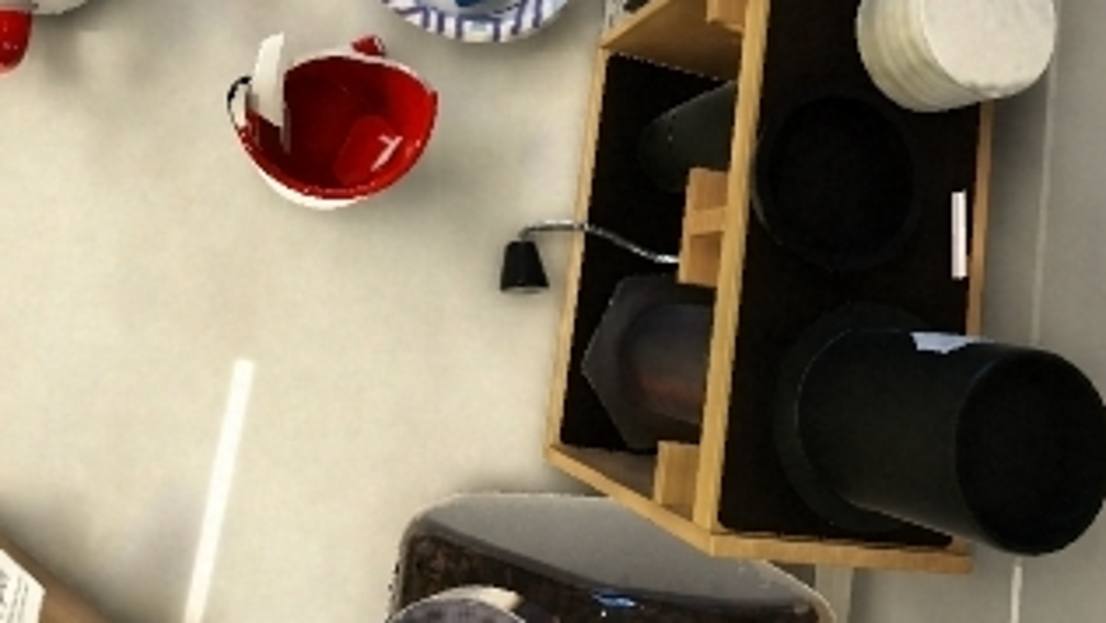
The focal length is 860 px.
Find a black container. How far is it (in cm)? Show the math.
Pixel: (988, 463)
Edges: (915, 524), (967, 336)
Span in pixels = √((967 − 915)² + (524 − 336)²) = 195 px
Physical span ≈ 6.6 cm
Distance from the camera = focal length × physical span / span in pixels = 860 × 6.6 / 195 = 29.1 cm
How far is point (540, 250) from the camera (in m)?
0.517
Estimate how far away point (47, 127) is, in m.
0.442
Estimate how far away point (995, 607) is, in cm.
36.3
